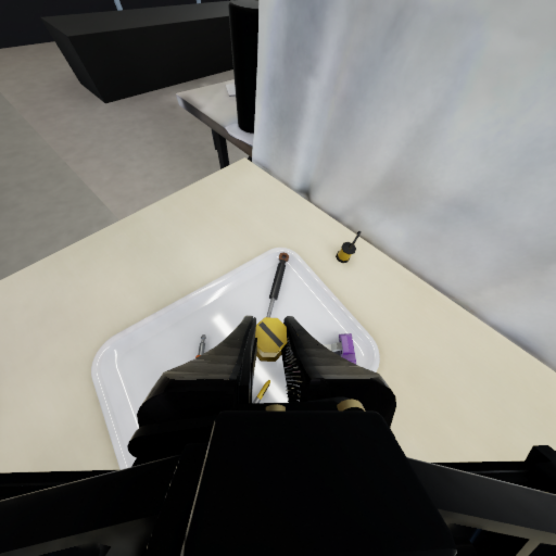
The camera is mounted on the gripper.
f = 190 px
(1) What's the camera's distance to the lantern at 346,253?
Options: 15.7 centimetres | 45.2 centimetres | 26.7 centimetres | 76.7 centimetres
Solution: 26.7 centimetres
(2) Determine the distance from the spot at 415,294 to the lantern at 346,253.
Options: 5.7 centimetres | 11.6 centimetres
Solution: 11.6 centimetres
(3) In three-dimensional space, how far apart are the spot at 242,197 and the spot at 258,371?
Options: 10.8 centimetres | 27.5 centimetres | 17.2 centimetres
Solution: 27.5 centimetres
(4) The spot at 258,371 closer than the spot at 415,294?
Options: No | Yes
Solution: Yes
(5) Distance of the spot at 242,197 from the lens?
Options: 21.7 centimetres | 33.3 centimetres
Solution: 33.3 centimetres
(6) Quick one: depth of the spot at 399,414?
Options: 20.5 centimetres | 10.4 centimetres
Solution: 20.5 centimetres
